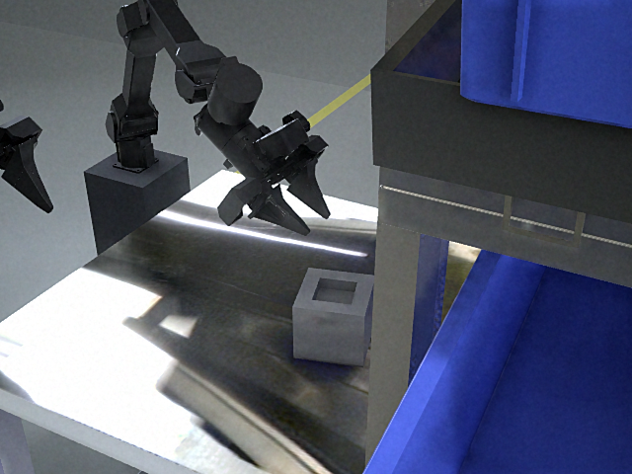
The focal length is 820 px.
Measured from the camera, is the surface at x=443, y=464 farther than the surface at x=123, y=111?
no
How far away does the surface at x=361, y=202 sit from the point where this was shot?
2990 mm
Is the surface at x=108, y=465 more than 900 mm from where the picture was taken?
yes
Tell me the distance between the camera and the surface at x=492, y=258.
635 mm
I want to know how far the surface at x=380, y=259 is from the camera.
600 mm
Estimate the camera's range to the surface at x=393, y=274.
601 mm
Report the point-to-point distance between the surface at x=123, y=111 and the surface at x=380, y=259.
965 mm
